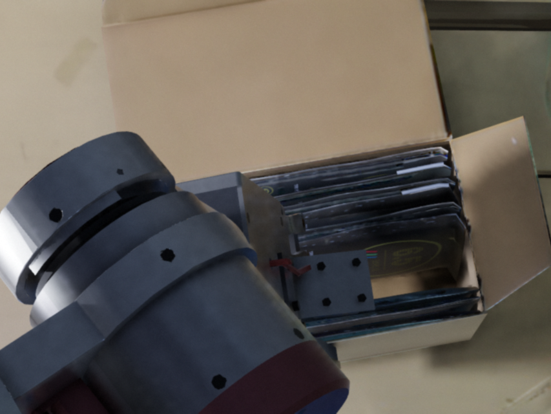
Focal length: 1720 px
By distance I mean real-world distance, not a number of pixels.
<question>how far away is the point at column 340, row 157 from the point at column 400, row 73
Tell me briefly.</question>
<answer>Close to 2.2 in.</answer>
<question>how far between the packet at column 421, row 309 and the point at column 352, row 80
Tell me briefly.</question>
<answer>5.0 in</answer>
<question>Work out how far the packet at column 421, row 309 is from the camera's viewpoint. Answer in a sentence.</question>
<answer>I'd say 34.4 in.</answer>
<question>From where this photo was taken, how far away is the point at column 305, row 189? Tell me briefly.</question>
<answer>Close to 35.7 in.</answer>
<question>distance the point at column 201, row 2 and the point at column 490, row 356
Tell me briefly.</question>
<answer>Around 10.0 in.</answer>
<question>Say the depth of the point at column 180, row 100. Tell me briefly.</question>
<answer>About 35.5 in.</answer>
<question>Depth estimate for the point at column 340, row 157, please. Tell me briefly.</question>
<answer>35.1 in or so.</answer>
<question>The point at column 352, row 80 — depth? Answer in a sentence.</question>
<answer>It's roughly 35.5 in from the lens.</answer>
